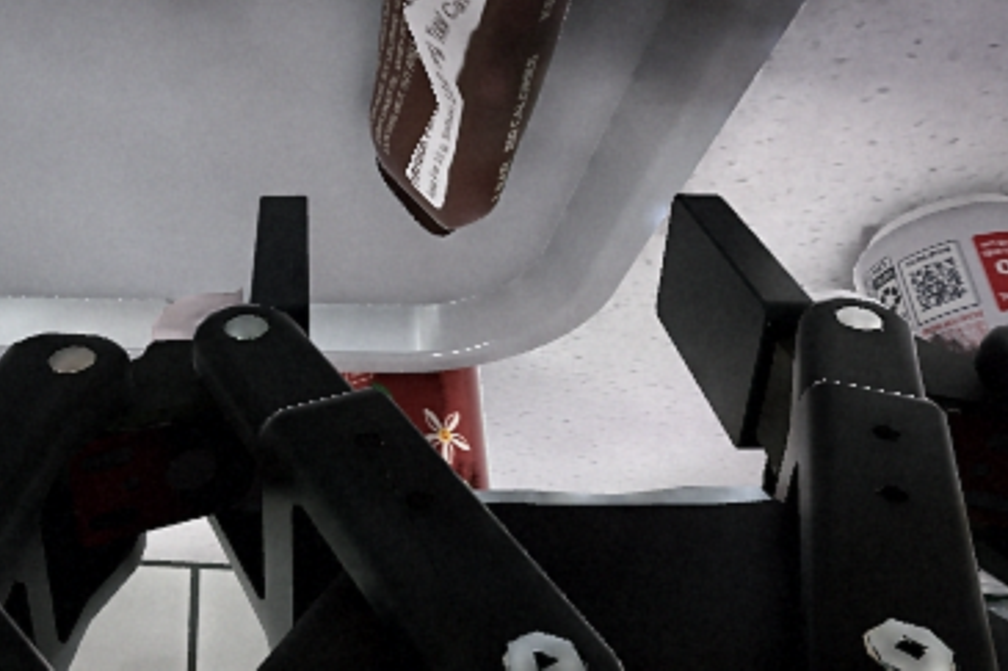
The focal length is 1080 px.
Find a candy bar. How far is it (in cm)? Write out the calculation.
Location: (451, 150)
Opposite edges: (381, 21), (549, 63)
Size in the image = √((549 − 381)² + (63 − 21)²) = 173 px
Physical size ≈ 3.6 cm
Distance = focal length × physical size ÷ size in the image = 1080 × 3.6 ÷ 173 = 22.5 cm
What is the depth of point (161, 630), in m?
0.599
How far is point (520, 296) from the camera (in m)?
0.343
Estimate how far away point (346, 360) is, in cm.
35.4
